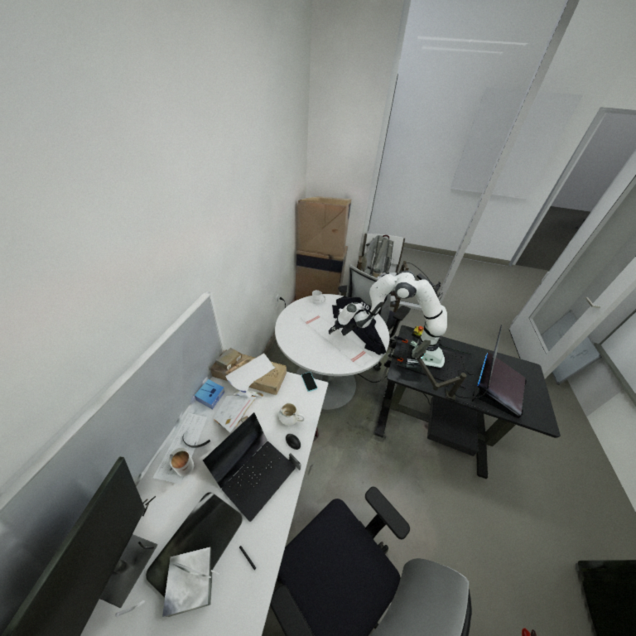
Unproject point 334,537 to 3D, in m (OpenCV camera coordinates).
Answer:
(0.084, 1.146, 1.444)

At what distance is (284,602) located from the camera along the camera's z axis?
112.8cm

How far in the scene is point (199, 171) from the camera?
4.401ft

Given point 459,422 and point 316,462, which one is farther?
point 459,422

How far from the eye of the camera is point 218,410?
1611 mm

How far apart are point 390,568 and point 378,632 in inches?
12.72

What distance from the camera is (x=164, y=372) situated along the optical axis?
1.337m

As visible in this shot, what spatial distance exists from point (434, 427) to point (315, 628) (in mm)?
1492

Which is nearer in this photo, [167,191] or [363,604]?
[167,191]

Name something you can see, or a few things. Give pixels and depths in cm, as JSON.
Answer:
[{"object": "laptop", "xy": [269, 467], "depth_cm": 140.5}, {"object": "blue box", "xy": [214, 392], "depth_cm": 167.1}, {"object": "white towel", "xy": [359, 354], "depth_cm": 202.7}, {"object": "tall cardboard box", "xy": [322, 235], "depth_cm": 297.2}]

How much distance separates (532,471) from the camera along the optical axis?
2.208 m

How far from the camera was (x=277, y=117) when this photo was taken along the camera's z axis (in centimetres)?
200.9

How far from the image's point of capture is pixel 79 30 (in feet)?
2.468

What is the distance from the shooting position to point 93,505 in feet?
2.779

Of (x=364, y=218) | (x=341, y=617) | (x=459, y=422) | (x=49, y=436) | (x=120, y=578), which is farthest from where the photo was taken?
(x=364, y=218)

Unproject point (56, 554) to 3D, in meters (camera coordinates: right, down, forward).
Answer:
(-0.713, 0.645, 0.756)

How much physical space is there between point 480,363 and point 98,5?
2.512 m

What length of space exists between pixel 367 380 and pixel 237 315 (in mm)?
1451
